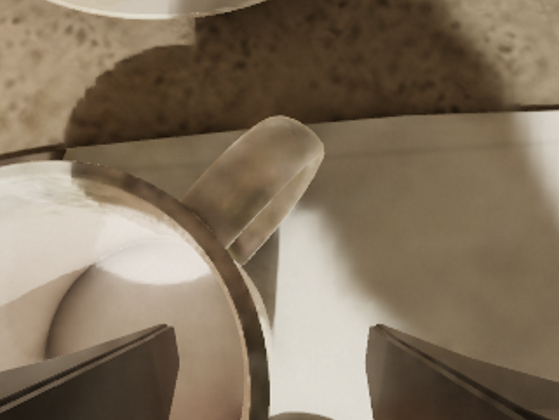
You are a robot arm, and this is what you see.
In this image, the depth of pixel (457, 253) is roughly 0.205 m.
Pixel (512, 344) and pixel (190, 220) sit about 0.148 m from each other.
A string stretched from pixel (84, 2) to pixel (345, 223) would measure 0.132 m.
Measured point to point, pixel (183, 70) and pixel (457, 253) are 0.138 m apart.
